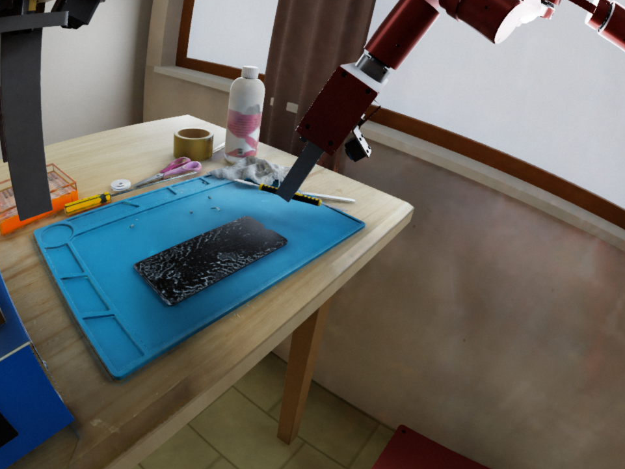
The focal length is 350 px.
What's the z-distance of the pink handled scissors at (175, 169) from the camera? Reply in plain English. The pink handled scissors at (175, 169) appears at a camera distance of 511 mm.
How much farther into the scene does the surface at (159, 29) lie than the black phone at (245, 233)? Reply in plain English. With the black phone at (245, 233) set to zero depth, the surface at (159, 29) sits at 661 mm.
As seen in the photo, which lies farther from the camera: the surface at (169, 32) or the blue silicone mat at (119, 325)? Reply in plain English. Between the surface at (169, 32) and the blue silicone mat at (119, 325), the one lying at greater depth is the surface at (169, 32).
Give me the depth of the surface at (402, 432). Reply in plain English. The estimated depth of the surface at (402, 432) from the camera is 799 mm.
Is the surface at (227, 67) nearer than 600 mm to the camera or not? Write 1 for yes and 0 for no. 0
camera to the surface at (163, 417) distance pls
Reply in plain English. The z-distance from the camera to the surface at (163, 417) is 214 mm.
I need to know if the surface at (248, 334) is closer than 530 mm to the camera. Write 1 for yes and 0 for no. 1
